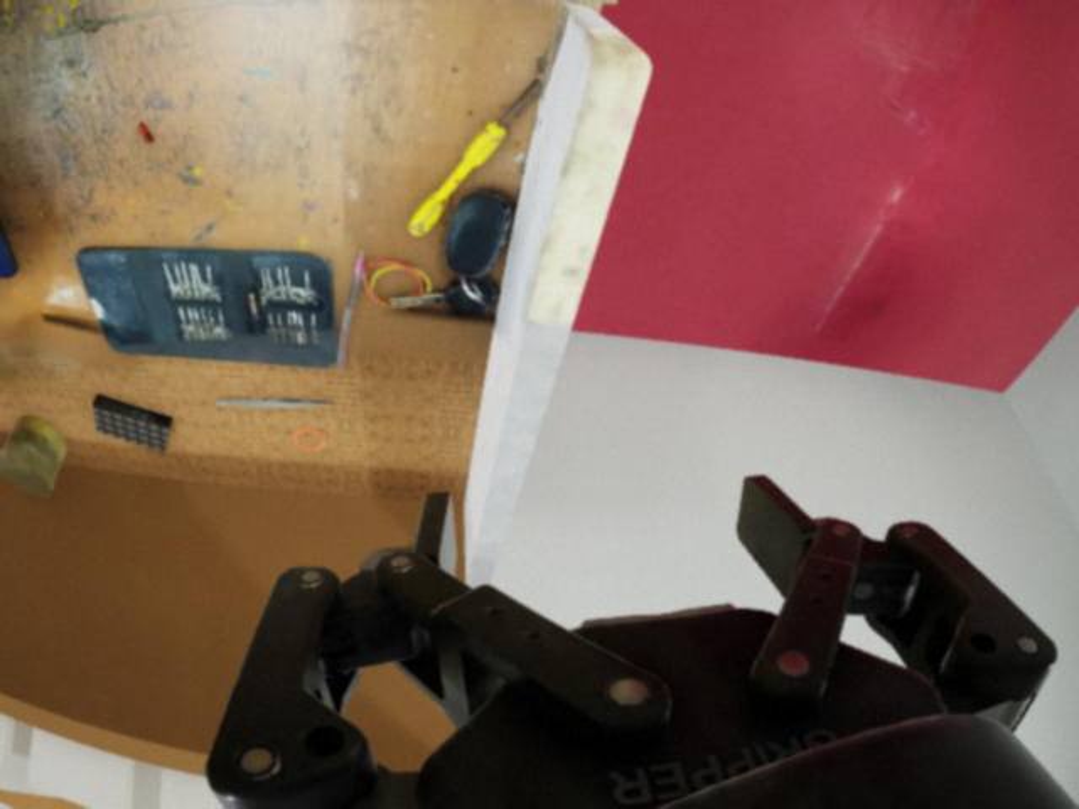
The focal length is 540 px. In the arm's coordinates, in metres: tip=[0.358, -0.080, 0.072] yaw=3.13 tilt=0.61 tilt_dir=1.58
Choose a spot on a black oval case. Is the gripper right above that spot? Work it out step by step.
Black oval case: at (493, 219)
Where the gripper would land: (558, 276)
Offset right in the picture ≈ -0.029 m
Offset up in the picture ≈ -0.022 m (measured parallel to the ground, though from here the point appears above the landing spot)
Picture right, in the arm's axes = (cos(yaw), sin(yaw)) = (cos(3.13), sin(3.13)) = (-1.000, 0.012)
Picture up, in the arm's axes = (-sin(yaw), cos(yaw)) = (-0.012, -1.000)
Move = offset right × picture right + offset up × picture up = -0.029 × (-1.000, 0.012) + (-0.022) × (-0.012, -1.000) = (0.029, 0.022) m
Goal = tip + move = (0.358, -0.080) + (0.029, 0.022) = (0.387, -0.058) m
Length of the move = √(0.029² + 0.022²) = 0.036 m
Lined up (within 0.02 m)? 0.036 ≥ 0.02, so no
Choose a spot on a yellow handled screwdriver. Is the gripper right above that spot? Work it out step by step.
Yellow handled screwdriver: at (483, 147)
Where the gripper would land: (558, 276)
Offset right in the picture ≈ -0.033 m
Offset up in the picture ≈ 0.026 m
Picture right, in the arm's axes = (cos(yaw), sin(yaw)) = (cos(3.13), sin(3.13)) = (-1.000, 0.012)
Picture up, in the arm's axes = (-sin(yaw), cos(yaw)) = (-0.012, -1.000)
Move = offset right × picture right + offset up × picture up = -0.033 × (-1.000, 0.012) + 0.026 × (-0.012, -1.000) = (0.033, -0.026) m
Goal = tip + move = (0.358, -0.080) + (0.033, -0.026) = (0.391, -0.106) m
Length of the move = √(0.033² + (-0.026)²) = 0.042 m
Lined up (within 0.02 m)? 0.042 ≥ 0.02, so no
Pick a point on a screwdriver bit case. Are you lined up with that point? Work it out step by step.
Screwdriver bit case: at (118, 305)
Where the gripper would land: (558, 276)
Offset right in the picture ≈ -0.333 m
Offset up in the picture ≈ -0.067 m
Picture right, in the arm's axes = (cos(yaw), sin(yaw)) = (cos(3.13), sin(3.13)) = (-1.000, 0.012)
Picture up, in the arm's axes = (-sin(yaw), cos(yaw)) = (-0.012, -1.000)
Move = offset right × picture right + offset up × picture up = -0.333 × (-1.000, 0.012) + (-0.067) × (-0.012, -1.000) = (0.334, 0.063) m
Goal = tip + move = (0.358, -0.080) + (0.334, 0.063) = (0.692, -0.017) m
Length of the move = √(0.334² + 0.063²) = 0.340 m
Lined up (within 0.02 m)? 0.340 ≥ 0.02, so no
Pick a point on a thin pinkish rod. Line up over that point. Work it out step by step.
Thin pinkish rod: at (351, 297)
Where the gripper would land: (558, 276)
Offset right in the picture ≈ -0.130 m
Offset up in the picture ≈ -0.084 m
Picture right, in the arm's axes = (cos(yaw), sin(yaw)) = (cos(3.13), sin(3.13)) = (-1.000, 0.012)
Picture up, in the arm's axes = (-sin(yaw), cos(yaw)) = (-0.012, -1.000)
Move = offset right × picture right + offset up × picture up = -0.130 × (-1.000, 0.012) + (-0.084) × (-0.012, -1.000) = (0.131, 0.082) m
Goal = tip + move = (0.358, -0.080) + (0.131, 0.082) = (0.489, 0.002) m
Length of the move = √(0.131² + 0.082²) = 0.155 m
Lined up to begin with (within 0.02 m)? 0.155 ≥ 0.02, so no
